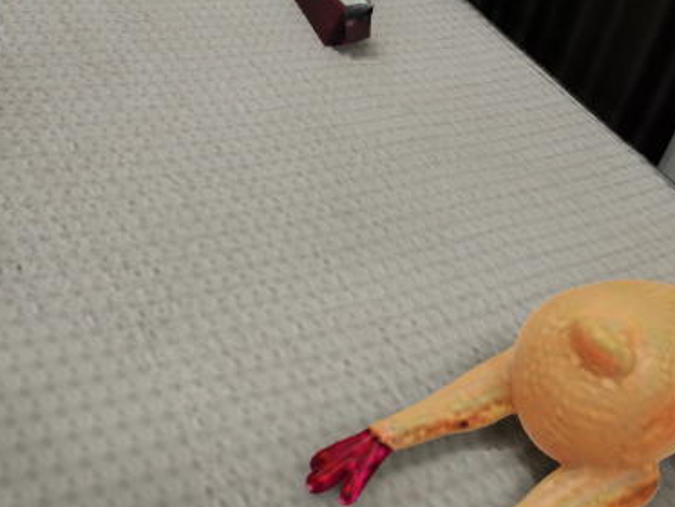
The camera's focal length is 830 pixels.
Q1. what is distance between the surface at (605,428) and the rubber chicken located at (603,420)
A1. I get 0.3 centimeters.

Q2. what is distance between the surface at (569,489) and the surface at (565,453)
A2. I get 1.3 centimeters.

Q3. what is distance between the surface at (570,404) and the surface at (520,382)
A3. I get 2.4 centimeters.

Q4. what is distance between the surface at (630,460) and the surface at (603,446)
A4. I get 1.3 centimeters.

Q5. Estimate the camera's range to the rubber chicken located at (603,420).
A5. The camera is 26.8 centimeters from the rubber chicken located at (603,420).

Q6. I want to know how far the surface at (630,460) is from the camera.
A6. Its depth is about 27.5 centimeters.

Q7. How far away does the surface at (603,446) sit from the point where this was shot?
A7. 27.1 centimeters, roughly.

